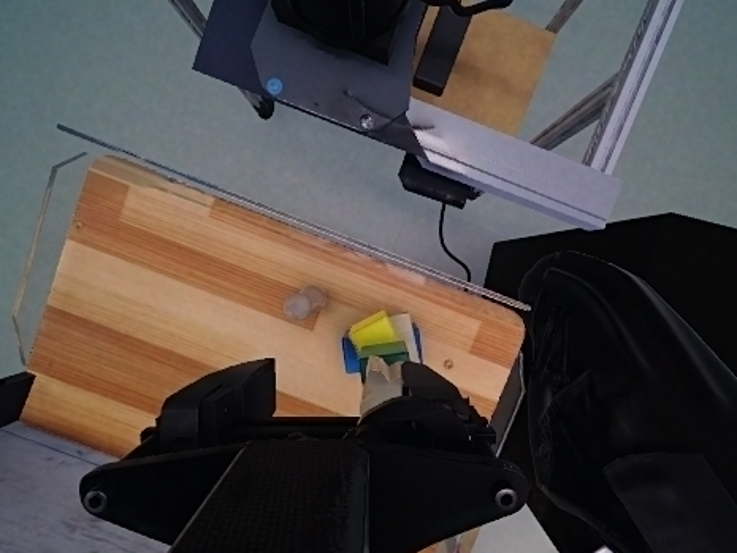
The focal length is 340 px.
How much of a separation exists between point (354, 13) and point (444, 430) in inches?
9.05

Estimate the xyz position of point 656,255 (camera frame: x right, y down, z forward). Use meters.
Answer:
(0.290, -0.020, 0.329)

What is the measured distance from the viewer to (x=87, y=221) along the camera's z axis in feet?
0.955

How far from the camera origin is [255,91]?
0.258 m

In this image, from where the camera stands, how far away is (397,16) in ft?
0.741

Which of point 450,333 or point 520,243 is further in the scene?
point 520,243

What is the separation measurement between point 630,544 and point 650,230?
311 millimetres

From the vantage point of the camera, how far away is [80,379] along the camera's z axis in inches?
11.70

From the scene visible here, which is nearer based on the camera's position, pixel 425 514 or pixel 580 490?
pixel 425 514

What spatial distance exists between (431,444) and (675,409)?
0.357 metres

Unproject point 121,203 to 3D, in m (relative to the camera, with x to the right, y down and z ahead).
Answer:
(-0.207, -0.061, 0.290)

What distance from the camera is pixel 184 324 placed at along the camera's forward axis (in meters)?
0.293

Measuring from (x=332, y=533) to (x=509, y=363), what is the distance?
27.1 centimetres

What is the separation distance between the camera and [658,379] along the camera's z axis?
0.305m

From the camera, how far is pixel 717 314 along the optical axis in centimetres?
32.9

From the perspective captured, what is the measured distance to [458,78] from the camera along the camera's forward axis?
2.080ft
